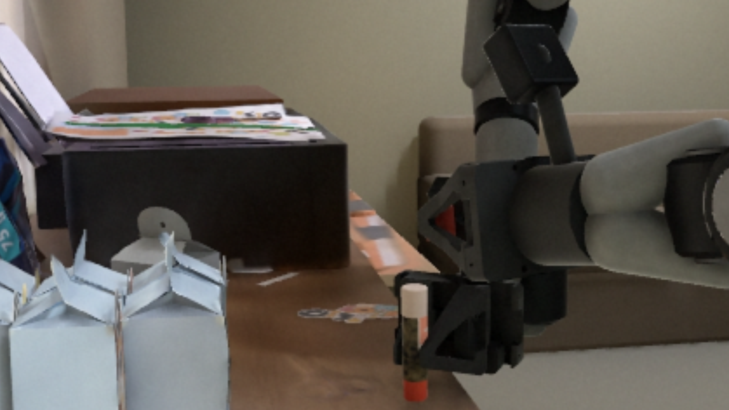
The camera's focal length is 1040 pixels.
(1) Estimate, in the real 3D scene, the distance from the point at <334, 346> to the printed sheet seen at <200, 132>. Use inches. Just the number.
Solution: 15.9
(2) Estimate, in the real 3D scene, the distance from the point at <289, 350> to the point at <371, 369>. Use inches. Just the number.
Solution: 3.5
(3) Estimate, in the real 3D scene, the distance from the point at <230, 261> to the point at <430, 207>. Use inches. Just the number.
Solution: 23.0
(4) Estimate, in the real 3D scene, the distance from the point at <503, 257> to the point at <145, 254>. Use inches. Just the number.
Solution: 14.2
